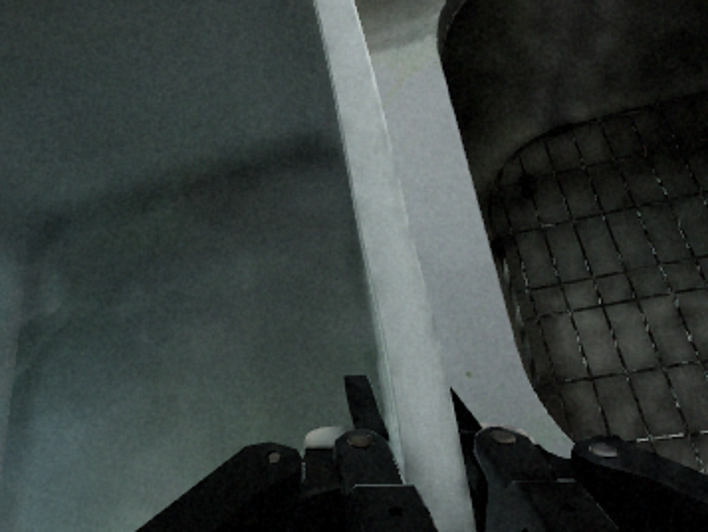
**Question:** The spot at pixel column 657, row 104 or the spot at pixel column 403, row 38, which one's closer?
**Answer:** The spot at pixel column 403, row 38.

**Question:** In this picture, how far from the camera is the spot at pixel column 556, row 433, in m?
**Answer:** 0.286 m.

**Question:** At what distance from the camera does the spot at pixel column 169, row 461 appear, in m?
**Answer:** 0.313 m.

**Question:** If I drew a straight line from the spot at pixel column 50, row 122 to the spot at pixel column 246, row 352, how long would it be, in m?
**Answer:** 0.186 m.

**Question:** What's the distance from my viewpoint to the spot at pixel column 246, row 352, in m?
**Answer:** 0.329 m.

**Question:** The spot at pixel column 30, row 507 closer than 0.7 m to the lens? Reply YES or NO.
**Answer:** YES.

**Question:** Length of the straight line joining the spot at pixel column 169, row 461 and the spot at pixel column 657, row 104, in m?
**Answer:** 0.553 m.

